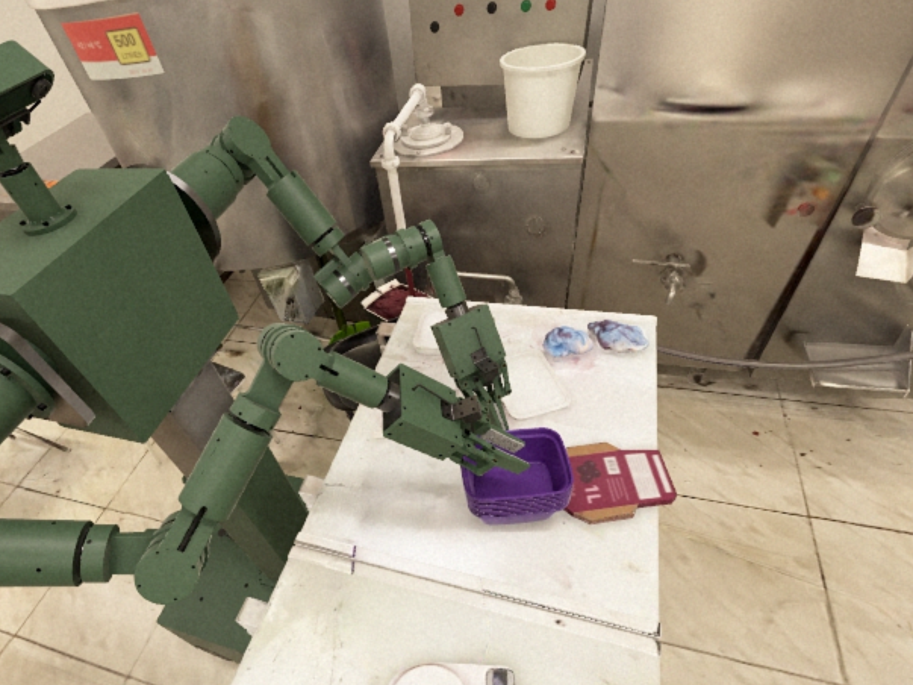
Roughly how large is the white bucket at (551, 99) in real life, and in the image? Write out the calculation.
Physical size ≈ 27.4 cm
Opposite edges: (542, 44), (542, 137)
Size in the image = 137 - 44 = 93 px
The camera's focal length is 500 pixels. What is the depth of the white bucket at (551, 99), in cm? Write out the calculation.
Depth = focal length · physical size / size in the image = 500 · 27.4 / 93 = 147.3 cm
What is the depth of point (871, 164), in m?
1.33
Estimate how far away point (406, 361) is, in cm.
116.7
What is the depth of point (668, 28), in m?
1.26
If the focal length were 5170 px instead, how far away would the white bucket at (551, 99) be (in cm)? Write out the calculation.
Depth = focal length · physical size / size in the image = 5170 · 27.4 / 93 = 1523.2 cm
